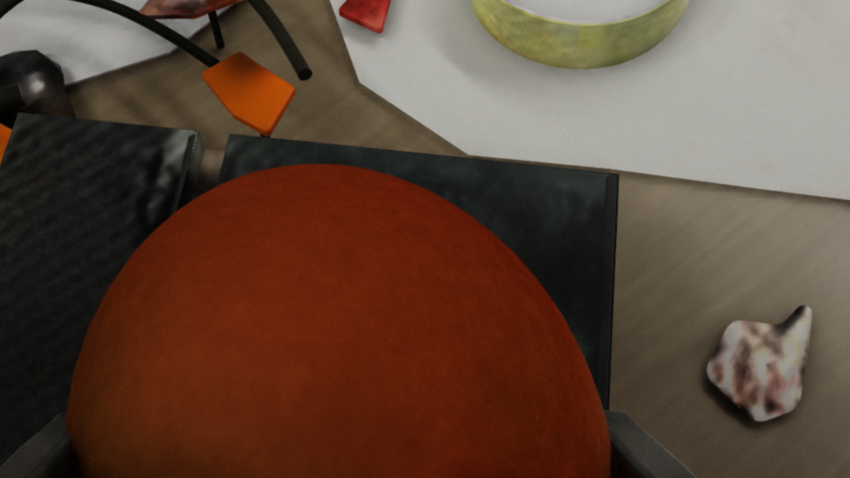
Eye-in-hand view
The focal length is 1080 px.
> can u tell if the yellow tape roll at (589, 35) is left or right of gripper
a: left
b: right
b
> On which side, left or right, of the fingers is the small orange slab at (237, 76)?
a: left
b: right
a
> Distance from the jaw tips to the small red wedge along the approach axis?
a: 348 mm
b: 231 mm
b
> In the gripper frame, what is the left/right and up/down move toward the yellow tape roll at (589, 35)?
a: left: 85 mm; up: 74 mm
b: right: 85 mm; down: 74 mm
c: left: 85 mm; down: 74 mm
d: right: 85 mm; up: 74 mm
d
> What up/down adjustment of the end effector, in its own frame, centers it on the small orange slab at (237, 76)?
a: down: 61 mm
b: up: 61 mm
b
